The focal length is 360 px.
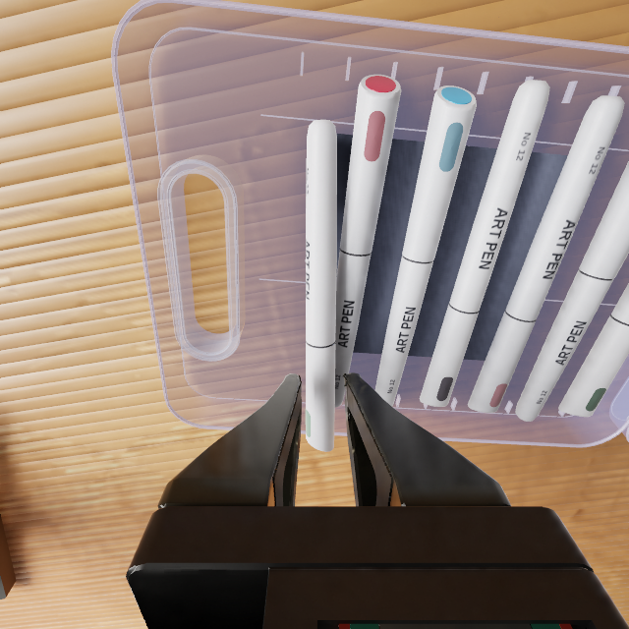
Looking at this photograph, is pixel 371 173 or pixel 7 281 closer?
pixel 371 173

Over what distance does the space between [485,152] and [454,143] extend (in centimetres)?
2.1

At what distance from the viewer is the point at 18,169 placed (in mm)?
127

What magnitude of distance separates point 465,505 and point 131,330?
0.489ft

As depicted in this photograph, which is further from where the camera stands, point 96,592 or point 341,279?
point 96,592

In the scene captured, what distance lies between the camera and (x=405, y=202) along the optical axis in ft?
0.434

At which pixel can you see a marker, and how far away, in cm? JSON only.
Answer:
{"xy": [324, 152], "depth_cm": 11.2}

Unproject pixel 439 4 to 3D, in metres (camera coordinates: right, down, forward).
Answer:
(0.037, -0.092, 0.106)

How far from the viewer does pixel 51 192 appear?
131mm

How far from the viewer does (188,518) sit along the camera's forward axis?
5.6 cm

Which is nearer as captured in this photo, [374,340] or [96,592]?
[374,340]

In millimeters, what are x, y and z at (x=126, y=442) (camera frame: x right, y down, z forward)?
(-103, 70, 196)

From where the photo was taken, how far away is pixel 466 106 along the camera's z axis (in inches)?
4.19

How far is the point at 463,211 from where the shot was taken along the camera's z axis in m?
0.134

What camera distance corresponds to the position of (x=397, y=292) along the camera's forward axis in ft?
0.462

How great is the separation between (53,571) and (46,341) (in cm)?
21.2

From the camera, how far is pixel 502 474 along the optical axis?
8.39 inches

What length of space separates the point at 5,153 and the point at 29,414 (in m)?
0.129
